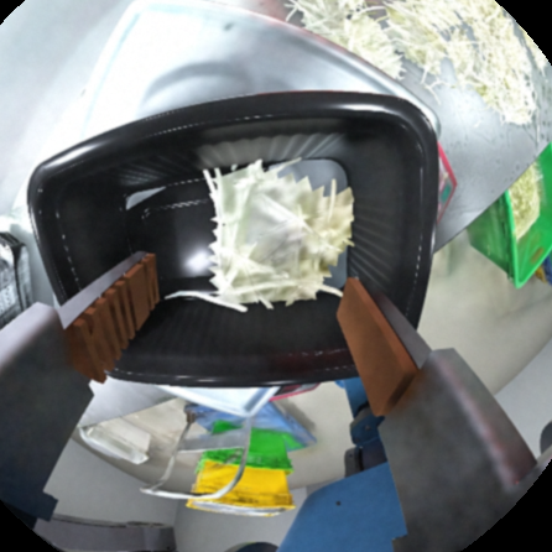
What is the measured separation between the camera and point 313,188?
4.87 inches

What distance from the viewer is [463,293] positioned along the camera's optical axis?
1.214 m

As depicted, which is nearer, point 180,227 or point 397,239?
point 397,239

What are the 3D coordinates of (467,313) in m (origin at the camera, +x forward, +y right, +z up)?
(1.287, 1.304, -0.274)

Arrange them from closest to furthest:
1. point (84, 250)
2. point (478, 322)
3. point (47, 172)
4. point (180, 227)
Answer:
point (47, 172) → point (84, 250) → point (180, 227) → point (478, 322)

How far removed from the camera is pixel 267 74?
3.73 inches

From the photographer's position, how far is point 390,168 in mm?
86

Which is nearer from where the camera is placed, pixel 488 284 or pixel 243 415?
pixel 243 415

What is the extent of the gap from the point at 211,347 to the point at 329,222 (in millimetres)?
93

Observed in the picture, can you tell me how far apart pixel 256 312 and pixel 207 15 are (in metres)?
0.180

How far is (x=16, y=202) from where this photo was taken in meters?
0.199

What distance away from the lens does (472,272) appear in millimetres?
1154

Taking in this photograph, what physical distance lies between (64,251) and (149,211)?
0.183 feet

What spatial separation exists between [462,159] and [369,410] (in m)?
0.366

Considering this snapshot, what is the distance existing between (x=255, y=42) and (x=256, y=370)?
6.76 inches

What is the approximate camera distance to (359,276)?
0.070 m

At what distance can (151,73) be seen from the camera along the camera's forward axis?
0.289 ft

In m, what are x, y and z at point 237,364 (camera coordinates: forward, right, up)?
(0.117, -0.019, -0.045)

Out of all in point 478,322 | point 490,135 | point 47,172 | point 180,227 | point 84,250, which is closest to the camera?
point 47,172

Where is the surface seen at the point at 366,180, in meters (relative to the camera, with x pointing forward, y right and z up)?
(0.105, 0.045, 0.045)

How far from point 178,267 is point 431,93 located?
307 mm

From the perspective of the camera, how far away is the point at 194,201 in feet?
0.414

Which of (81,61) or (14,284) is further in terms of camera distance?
(14,284)
